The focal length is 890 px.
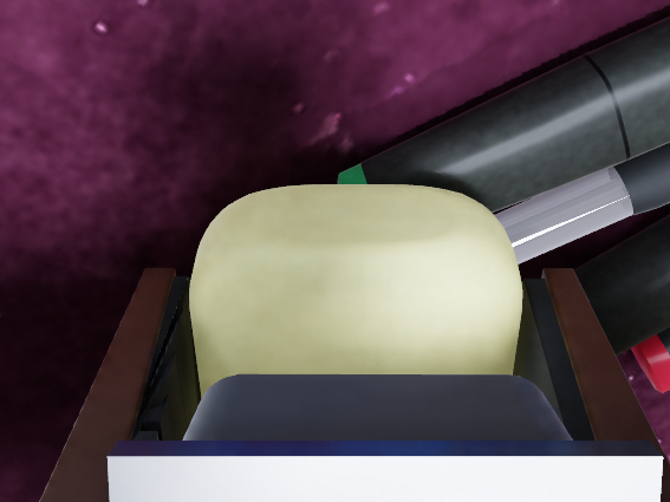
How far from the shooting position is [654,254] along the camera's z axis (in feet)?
0.49

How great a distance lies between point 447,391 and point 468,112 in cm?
8.4

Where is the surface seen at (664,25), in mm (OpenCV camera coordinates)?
(48, -33, 130)

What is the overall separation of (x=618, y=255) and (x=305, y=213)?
63 millimetres

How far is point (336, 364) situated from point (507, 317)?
0.077 ft

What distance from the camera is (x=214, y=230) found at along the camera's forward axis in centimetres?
12.0

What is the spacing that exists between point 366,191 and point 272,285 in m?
0.02

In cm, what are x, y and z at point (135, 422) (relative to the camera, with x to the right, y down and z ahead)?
(-2.3, 2.0, 10.5)

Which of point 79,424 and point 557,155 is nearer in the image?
point 79,424

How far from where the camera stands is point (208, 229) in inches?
4.85

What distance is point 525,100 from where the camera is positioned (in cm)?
13.0

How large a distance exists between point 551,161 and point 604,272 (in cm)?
3.1

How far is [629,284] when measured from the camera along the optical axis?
14.8 centimetres

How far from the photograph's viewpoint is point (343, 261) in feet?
0.37

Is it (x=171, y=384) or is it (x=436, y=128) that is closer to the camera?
(x=171, y=384)

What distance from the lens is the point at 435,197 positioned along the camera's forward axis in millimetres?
121

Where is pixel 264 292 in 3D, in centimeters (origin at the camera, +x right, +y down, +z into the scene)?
(-0.9, 0.5, 11.3)

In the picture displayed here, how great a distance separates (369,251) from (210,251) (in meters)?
0.02

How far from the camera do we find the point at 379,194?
122 millimetres

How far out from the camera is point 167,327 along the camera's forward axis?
0.390 ft
